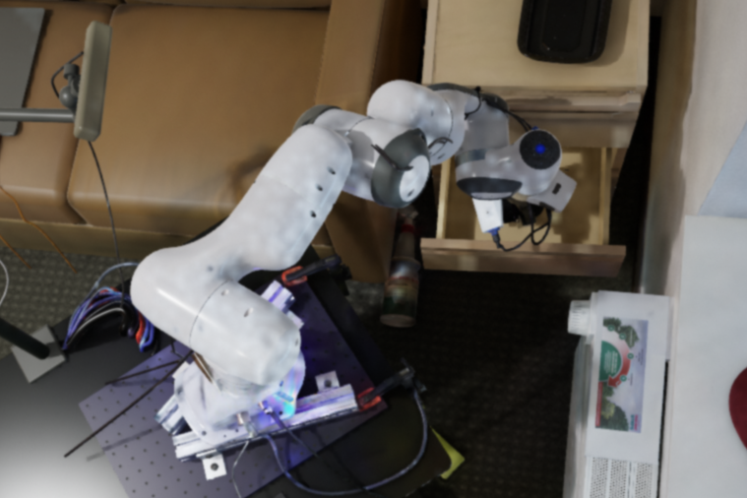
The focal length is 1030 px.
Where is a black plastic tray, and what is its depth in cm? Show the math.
Position in the image: (571, 8)
Edge pixels: (522, 3), (610, 16)
Span in pixels = sqrt((610 - 522)**2 + (16 - 3)**2) = 89 px
True span ~ 15.3 cm
Distance = focal length * true span / span in pixels = 1030 * 15.3 / 89 = 177.1 cm
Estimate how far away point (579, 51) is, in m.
1.84
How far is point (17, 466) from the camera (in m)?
1.82
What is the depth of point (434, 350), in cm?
249.8
